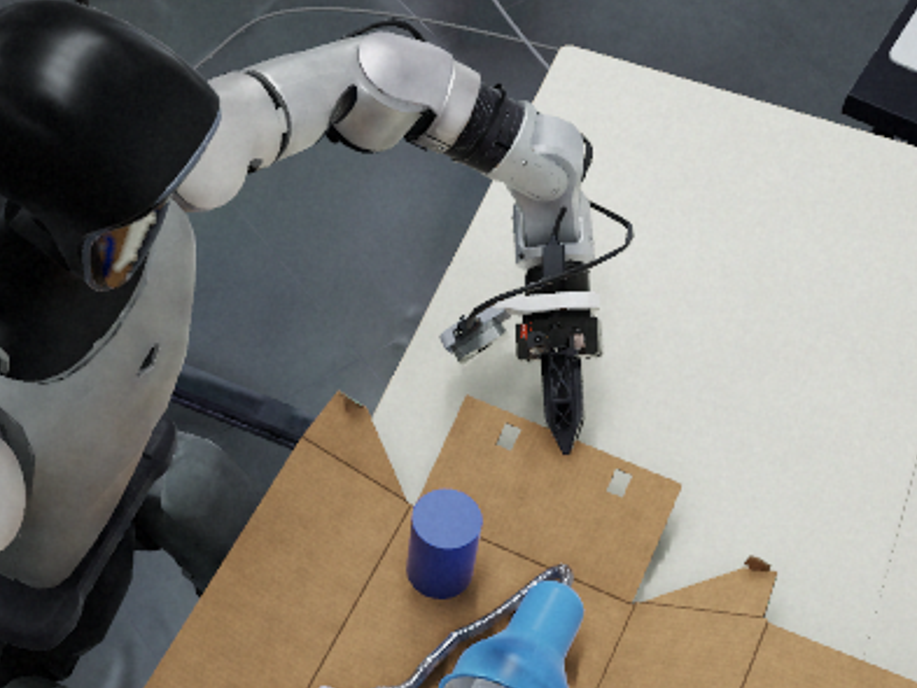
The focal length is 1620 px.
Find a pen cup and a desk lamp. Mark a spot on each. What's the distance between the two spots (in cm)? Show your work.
Pen cup: pixel (432, 574), depth ≈ 117.3 cm
Desk lamp: pixel (488, 679), depth ≈ 106.9 cm
Offset across the image ≈ 6.4 cm
Depth offset = 117.3 − 106.9 = 10.4 cm
Total distance = √(offset across the image² + depth offset²) = √(6.4² + 10.4²) = 12.2 cm
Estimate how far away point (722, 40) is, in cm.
269.6
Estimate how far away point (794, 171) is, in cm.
146.5
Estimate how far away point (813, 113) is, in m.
2.60
